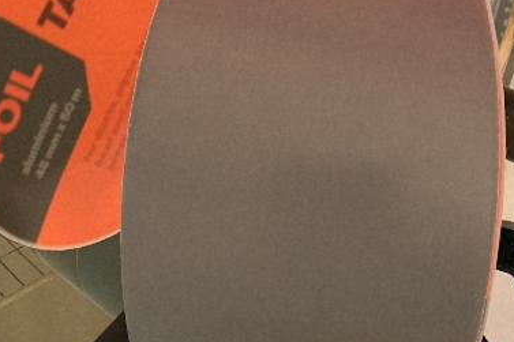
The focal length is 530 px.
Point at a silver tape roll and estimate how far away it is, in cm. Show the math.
Position in the image: (363, 101)
Endpoints: (123, 173), (502, 198)
Apparent size = √((502 - 123)² + (198 - 173)²) = 380 px
Actual size ≈ 5.1 cm
Depth = focal length × actual size / apparent size = 530 × 5.1 / 380 = 7.1 cm
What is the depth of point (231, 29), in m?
0.07
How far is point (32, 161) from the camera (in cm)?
13.7
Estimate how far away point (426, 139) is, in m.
0.07
